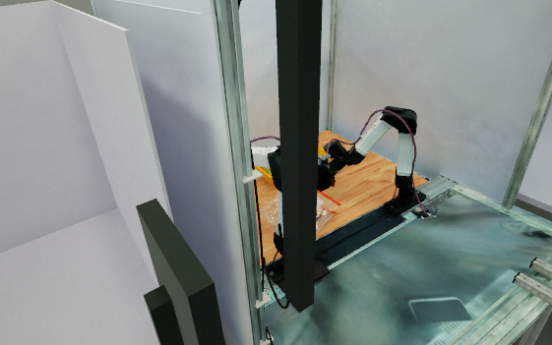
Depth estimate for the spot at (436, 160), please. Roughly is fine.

~1.7 m

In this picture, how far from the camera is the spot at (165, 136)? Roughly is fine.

~0.9 m

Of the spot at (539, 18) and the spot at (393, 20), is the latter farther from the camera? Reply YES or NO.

YES

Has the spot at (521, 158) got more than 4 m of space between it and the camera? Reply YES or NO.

NO

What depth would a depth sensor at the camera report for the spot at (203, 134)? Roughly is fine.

~0.6 m

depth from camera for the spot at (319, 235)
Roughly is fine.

~1.4 m

